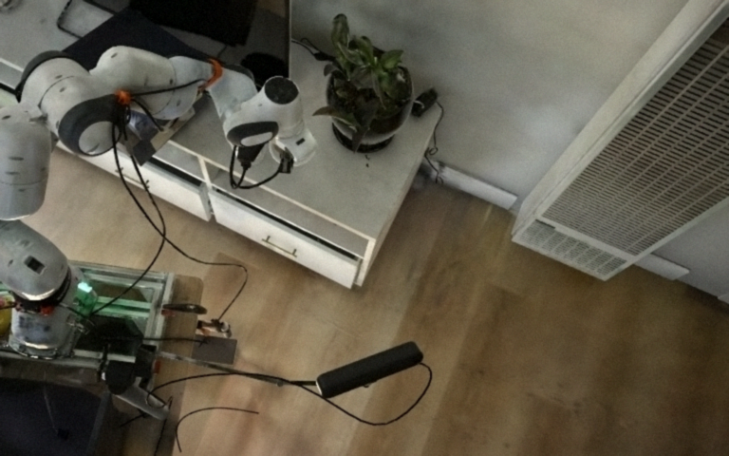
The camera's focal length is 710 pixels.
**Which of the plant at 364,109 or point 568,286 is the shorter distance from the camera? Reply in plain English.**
The plant at 364,109 sits closer.

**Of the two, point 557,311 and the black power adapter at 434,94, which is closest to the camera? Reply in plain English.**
The black power adapter at 434,94 is nearer the lens.

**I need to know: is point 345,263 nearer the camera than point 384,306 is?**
Yes

